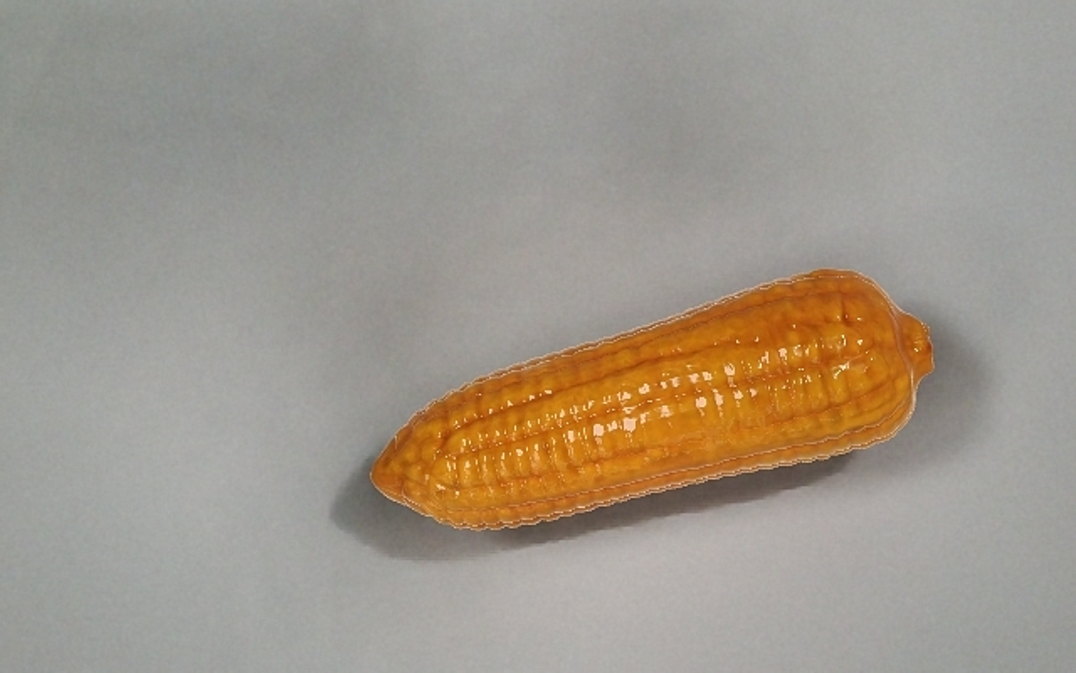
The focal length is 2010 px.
Looking at this picture, how long is the orange corn?
Options: 53.8cm | 13.6cm | 27.1cm
13.6cm
In this image, is the orange corn narrower than 7cm?
Options: Yes | No
Yes
